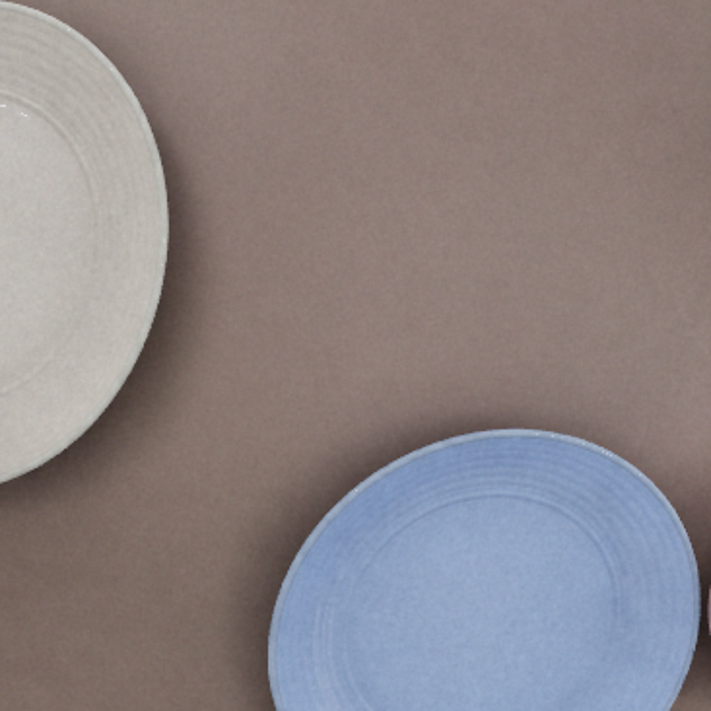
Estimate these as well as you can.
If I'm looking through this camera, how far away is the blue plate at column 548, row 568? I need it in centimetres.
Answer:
About 32.6 centimetres.
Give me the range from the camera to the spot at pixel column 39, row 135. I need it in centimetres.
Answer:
About 28.9 centimetres.
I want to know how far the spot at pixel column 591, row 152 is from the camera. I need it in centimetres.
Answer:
About 32.0 centimetres.
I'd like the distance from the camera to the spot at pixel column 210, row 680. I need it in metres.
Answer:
About 0.317 metres.
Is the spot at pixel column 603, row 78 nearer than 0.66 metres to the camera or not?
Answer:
Yes.
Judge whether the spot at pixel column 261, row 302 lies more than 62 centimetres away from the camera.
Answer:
No.
